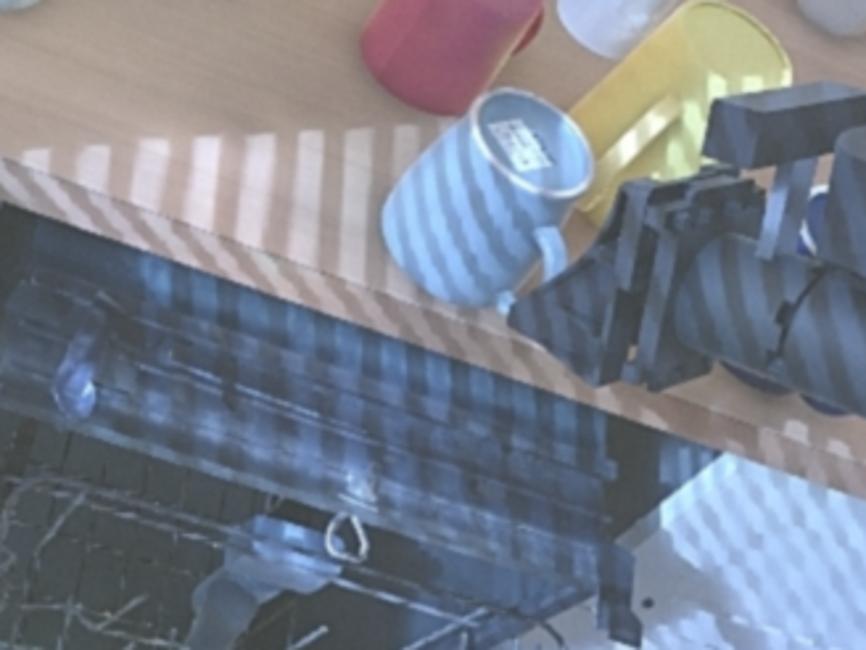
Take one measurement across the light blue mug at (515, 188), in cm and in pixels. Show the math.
Real span ~ 11.9 cm
Endpoints: (422, 286), (577, 124)
Span in the image = sqrt((577 - 422)**2 + (286 - 124)**2) = 224 px
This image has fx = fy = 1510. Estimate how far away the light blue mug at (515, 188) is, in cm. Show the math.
Distance = focal length * real span / span in the image = 1510 * 11.9 / 224 = 80.2 cm
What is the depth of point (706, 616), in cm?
107.7
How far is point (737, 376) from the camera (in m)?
0.89
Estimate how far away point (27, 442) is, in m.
1.00
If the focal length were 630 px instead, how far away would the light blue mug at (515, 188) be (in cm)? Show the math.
Distance = focal length * real span / span in the image = 630 * 11.9 / 224 = 33.5 cm
